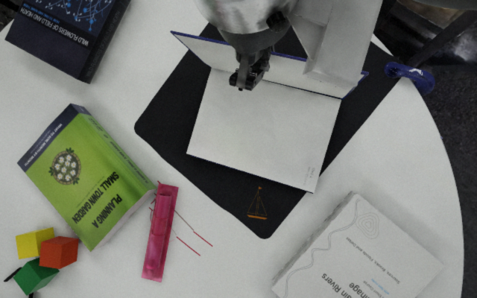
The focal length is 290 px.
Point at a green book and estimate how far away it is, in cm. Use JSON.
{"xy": [68, 174], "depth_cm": 60.5}
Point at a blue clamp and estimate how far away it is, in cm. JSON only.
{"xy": [395, 68], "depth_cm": 52.9}
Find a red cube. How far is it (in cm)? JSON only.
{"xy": [58, 255], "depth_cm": 59.6}
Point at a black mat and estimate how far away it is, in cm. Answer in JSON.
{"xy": [226, 188], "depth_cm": 59.0}
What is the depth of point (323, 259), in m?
0.519
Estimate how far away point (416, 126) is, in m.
0.537
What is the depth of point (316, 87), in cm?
48.8
